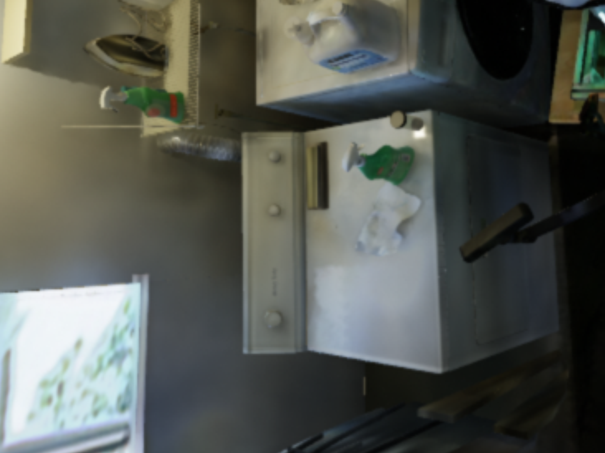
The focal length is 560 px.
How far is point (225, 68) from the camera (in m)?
2.297
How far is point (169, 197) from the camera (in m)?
2.063
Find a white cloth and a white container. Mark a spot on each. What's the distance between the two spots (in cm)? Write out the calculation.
White cloth: pixel (376, 237), depth ≈ 171.2 cm
White container: pixel (352, 43), depth ≈ 149.1 cm
Offset in the image plane ≈ 54.4 cm
Depth offset = 171.2 − 149.1 = 22.1 cm
Total distance = √(offset in the image plane² + depth offset²) = √(54.4² + 22.1²) = 58.7 cm
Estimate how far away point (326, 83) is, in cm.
177.8
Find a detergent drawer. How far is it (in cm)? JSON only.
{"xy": [435, 60], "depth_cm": 160.8}
